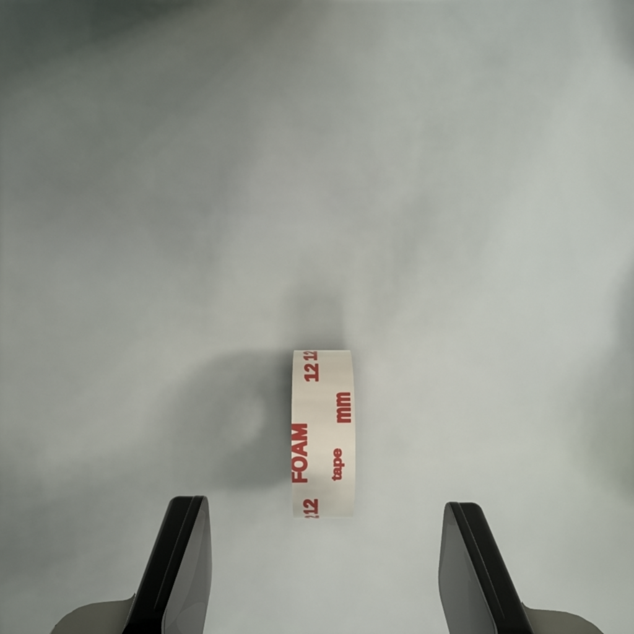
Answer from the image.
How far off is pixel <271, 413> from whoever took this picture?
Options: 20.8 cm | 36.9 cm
20.8 cm
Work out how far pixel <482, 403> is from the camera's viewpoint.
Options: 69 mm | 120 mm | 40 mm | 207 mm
207 mm
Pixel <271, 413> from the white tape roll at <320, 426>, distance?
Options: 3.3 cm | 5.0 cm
5.0 cm
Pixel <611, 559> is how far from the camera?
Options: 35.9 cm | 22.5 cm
22.5 cm
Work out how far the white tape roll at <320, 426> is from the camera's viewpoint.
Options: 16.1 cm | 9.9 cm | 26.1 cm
16.1 cm
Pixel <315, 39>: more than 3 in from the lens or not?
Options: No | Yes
Yes
